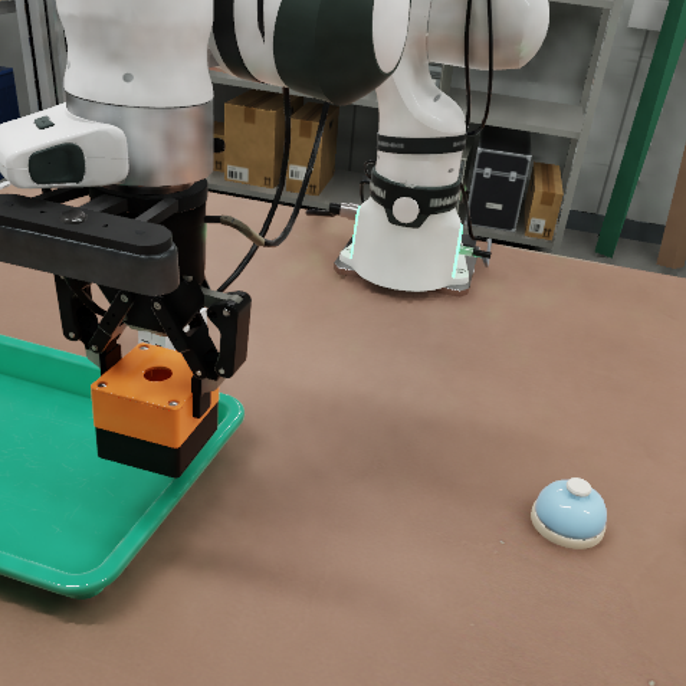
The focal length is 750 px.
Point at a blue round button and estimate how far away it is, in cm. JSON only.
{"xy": [584, 517], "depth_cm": 63.7}
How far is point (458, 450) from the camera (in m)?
0.750
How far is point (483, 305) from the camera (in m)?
1.033
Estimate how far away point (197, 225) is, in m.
0.498
